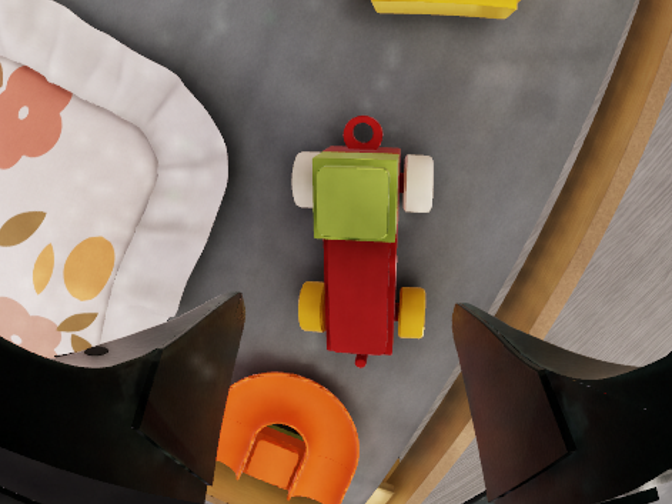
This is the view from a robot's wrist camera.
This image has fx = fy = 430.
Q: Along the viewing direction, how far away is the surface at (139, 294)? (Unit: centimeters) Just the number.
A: 23
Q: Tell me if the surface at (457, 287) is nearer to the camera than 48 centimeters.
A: yes
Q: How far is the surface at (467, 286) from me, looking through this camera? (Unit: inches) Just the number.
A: 9
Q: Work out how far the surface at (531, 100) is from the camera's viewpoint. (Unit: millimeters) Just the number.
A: 181
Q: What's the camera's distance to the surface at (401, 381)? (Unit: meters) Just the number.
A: 0.25
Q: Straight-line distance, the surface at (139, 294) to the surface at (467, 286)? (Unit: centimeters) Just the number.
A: 18
